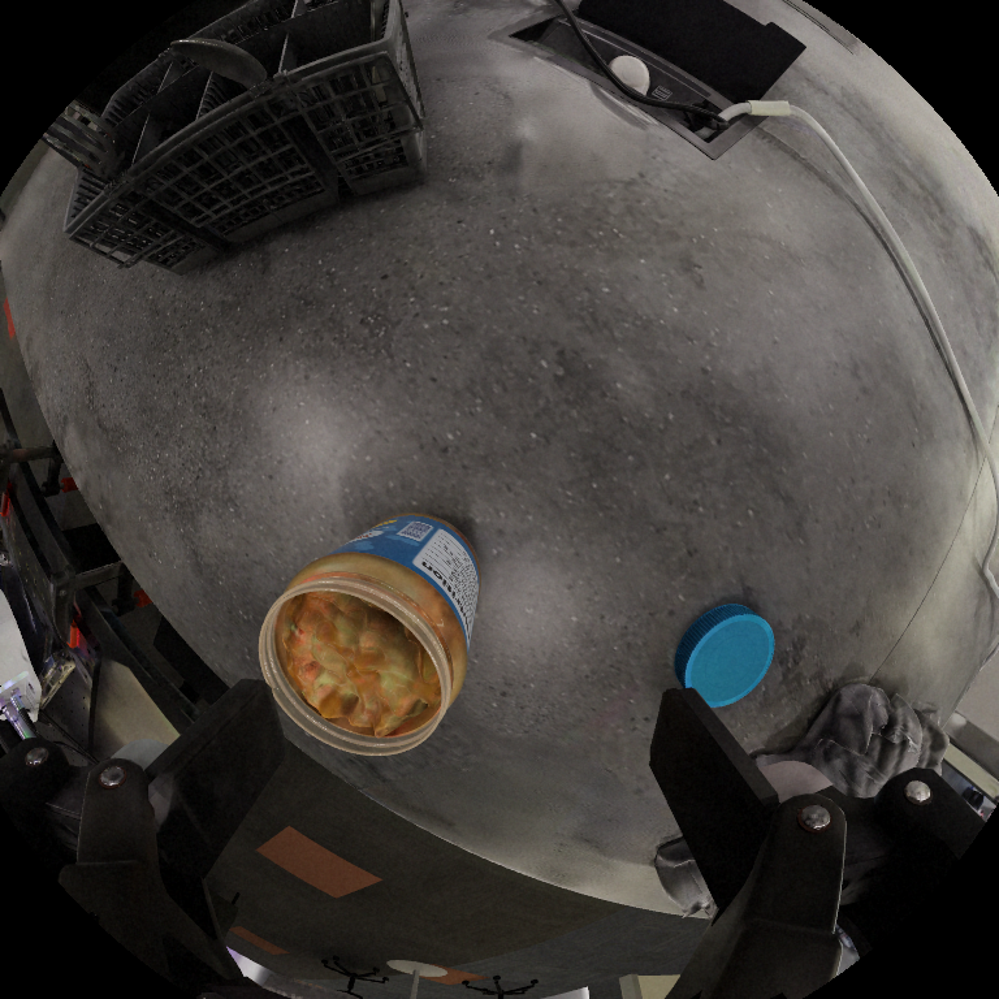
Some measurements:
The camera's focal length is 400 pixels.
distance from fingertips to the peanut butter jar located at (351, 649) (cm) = 6
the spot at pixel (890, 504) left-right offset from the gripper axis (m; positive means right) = 0.33
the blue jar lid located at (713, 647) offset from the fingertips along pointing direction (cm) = 13
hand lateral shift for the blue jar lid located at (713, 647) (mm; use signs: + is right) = 145
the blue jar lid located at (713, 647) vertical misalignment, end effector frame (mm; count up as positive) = -58
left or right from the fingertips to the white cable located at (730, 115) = right
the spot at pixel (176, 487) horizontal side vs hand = left
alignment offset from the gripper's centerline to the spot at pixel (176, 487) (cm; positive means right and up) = (-23, 4)
